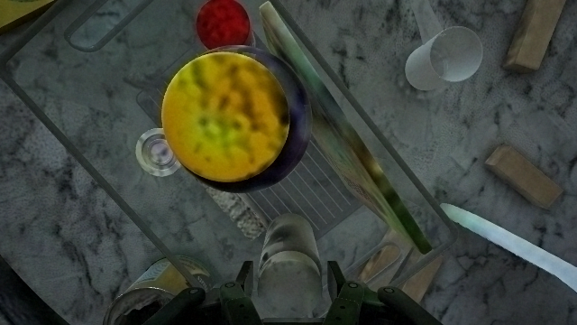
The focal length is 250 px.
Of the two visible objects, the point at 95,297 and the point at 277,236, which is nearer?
the point at 277,236

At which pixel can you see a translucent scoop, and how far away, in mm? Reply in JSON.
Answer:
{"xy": [444, 60], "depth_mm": 261}

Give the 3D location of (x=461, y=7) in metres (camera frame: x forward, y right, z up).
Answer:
(0.257, 0.176, 0.157)

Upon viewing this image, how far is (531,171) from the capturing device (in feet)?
0.850

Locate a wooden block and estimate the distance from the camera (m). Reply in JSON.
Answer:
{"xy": [501, 162], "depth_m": 0.258}

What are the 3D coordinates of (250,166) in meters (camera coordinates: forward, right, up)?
(0.109, -0.017, -0.002)

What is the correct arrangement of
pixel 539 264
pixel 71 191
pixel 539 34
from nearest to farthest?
pixel 539 264, pixel 539 34, pixel 71 191

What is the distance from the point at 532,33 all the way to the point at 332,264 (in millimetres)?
291

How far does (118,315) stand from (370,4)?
1.250 feet

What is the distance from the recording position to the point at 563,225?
28.2 centimetres

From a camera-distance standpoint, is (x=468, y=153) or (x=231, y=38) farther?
(x=468, y=153)

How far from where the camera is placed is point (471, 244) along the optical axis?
0.284 meters

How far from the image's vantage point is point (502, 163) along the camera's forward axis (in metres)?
0.258

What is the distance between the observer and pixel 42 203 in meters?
0.279

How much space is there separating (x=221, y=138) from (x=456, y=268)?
31.3cm

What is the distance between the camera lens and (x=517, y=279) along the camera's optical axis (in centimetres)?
28.9

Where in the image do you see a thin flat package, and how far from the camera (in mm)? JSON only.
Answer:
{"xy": [324, 105], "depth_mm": 113}

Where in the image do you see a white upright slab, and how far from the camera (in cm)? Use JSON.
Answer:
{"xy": [570, 273], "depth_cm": 16.8}

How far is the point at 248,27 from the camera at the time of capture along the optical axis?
20.6 cm

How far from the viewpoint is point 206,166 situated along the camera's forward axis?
0.357ft

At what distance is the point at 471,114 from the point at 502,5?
11.1 cm
